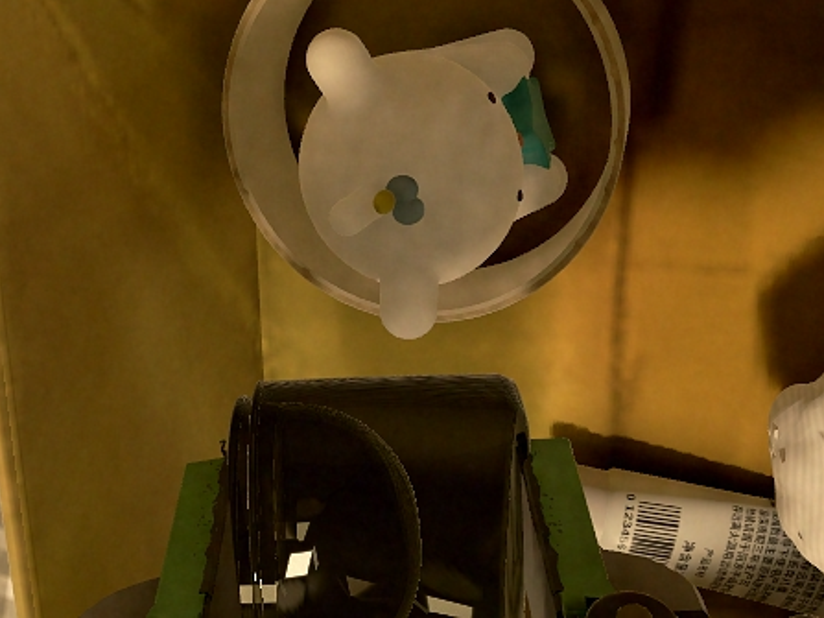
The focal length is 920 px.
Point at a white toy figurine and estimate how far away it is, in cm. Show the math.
Location: (408, 133)
Endpoints: (431, 326), (434, 48)
Apparent size = √((434 - 431)² + (326 - 48)²) = 278 px
Actual size ≈ 5.1 cm
Depth = focal length · actual size / apparent size = 920 · 5.1 / 278 = 16.9 cm
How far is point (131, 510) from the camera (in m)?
0.187
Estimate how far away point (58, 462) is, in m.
0.161
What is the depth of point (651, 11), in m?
0.193
